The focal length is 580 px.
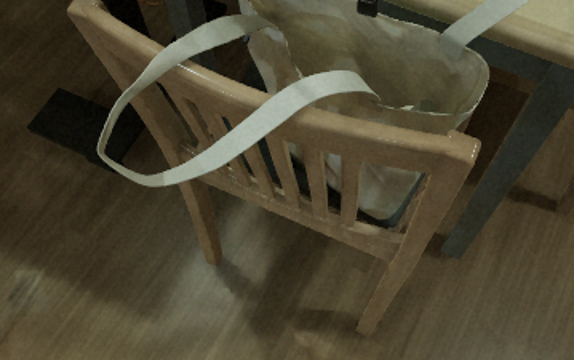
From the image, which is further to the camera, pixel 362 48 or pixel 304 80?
pixel 362 48

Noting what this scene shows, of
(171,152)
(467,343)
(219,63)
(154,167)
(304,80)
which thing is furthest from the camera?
(219,63)

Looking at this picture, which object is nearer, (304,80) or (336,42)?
(304,80)

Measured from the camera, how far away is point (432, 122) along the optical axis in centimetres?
66.2

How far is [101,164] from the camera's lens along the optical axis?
56.41 inches

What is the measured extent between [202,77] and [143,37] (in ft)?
0.281

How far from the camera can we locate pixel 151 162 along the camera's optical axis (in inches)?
60.54

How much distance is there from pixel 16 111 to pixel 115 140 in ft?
1.229

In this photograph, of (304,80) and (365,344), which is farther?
(365,344)

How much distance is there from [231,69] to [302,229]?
54.2cm

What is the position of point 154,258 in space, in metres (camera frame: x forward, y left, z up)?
(1.415, 0.325, -0.191)

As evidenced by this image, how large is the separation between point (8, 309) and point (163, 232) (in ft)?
1.297

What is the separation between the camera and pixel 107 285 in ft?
4.551

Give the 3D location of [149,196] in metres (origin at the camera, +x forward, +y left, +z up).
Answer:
(1.493, 0.355, -0.041)

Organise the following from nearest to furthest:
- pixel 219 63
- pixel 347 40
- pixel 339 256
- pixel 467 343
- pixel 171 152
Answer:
pixel 347 40 → pixel 171 152 → pixel 467 343 → pixel 339 256 → pixel 219 63

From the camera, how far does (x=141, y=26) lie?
144.6 cm

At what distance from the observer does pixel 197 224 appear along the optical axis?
4.061 ft

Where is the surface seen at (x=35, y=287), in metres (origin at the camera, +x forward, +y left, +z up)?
(1.390, 0.601, -0.256)

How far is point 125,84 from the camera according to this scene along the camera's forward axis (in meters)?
0.762

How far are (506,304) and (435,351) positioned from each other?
0.670 ft

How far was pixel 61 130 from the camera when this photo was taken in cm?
148.3

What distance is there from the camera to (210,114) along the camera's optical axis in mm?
677

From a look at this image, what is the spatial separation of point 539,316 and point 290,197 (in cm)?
78.9
